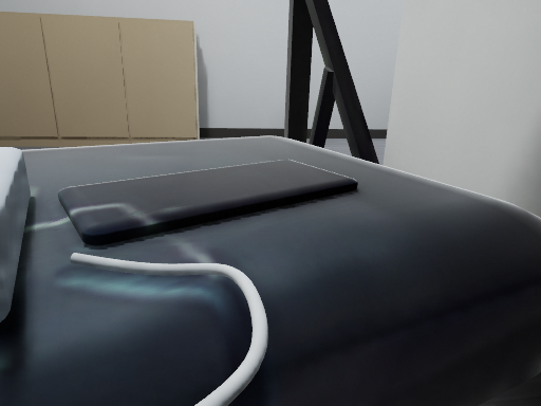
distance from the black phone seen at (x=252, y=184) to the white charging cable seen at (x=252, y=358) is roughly 14.8 cm
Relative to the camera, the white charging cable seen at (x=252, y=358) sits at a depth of 9.0 cm.
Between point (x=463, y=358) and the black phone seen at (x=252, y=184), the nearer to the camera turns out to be point (x=463, y=358).
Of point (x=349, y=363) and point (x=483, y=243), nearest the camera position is point (x=349, y=363).
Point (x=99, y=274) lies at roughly 14.0 cm from the camera.
